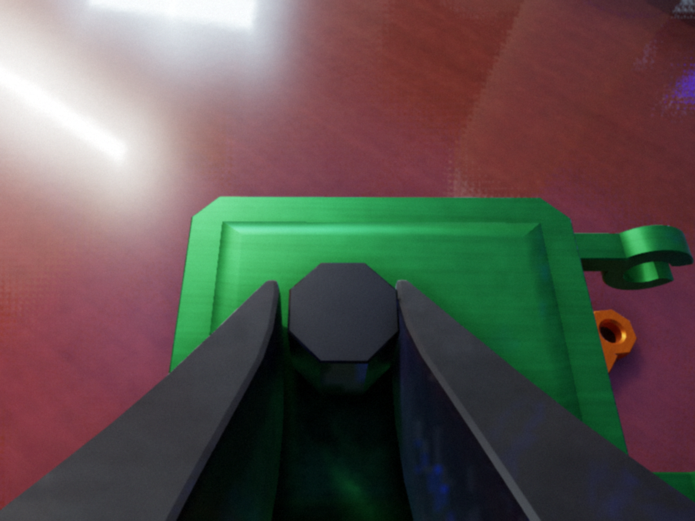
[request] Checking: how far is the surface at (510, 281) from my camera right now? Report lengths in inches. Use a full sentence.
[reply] Measured from the camera, the surface at (510, 281) is 4.1 inches away.
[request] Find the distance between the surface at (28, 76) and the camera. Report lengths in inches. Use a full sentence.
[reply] From the lens, the surface at (28, 76) is about 7.9 inches away.
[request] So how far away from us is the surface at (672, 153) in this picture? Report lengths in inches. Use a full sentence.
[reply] The surface at (672, 153) sits 8.7 inches from the camera.
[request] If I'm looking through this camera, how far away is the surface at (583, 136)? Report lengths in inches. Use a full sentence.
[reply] Relative to the camera, the surface at (583, 136) sits at a depth of 8.6 inches.
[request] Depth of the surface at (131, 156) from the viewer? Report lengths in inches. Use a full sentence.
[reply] The depth of the surface at (131, 156) is 7.4 inches.
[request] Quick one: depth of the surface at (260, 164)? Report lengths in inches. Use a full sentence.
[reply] The range from the camera to the surface at (260, 164) is 7.6 inches.
